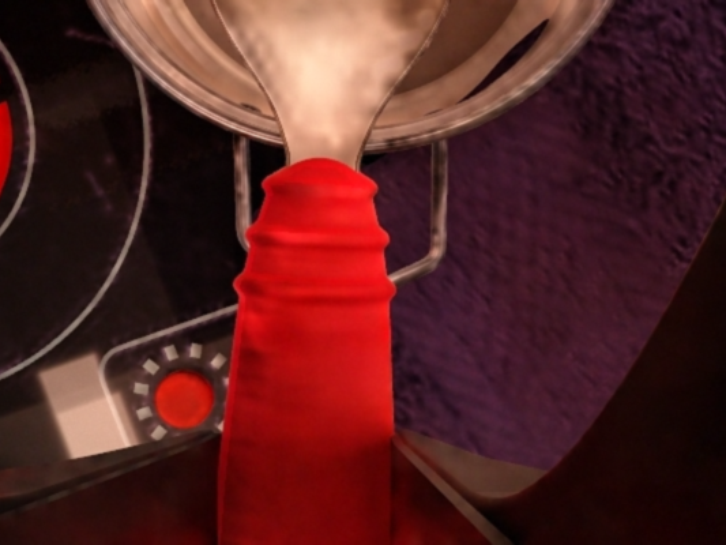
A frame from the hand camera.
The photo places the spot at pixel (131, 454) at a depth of 3 inches.
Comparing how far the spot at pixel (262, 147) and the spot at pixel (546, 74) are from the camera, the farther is the spot at pixel (262, 147).
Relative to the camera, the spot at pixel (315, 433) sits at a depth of 4 inches.
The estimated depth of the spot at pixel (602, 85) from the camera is 7 inches.
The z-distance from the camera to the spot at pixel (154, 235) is 7 inches.
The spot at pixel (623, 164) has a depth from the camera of 7 inches.
